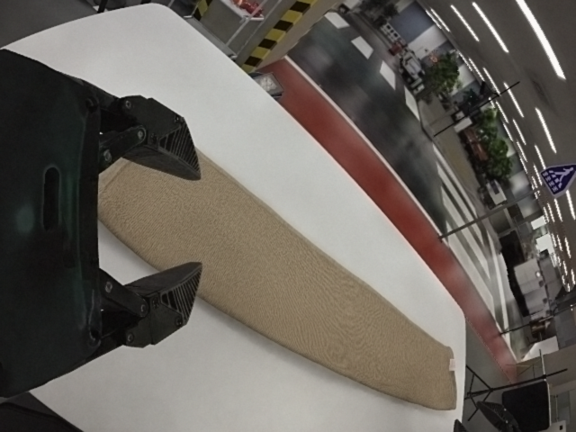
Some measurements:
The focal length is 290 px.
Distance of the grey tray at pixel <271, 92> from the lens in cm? ~196.2 cm
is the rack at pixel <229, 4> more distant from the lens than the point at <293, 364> Yes
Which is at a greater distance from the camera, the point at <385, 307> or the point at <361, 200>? The point at <361, 200>
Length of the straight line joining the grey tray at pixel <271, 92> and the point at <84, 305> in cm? ~211.2 cm
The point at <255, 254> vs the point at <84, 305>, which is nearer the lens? The point at <84, 305>
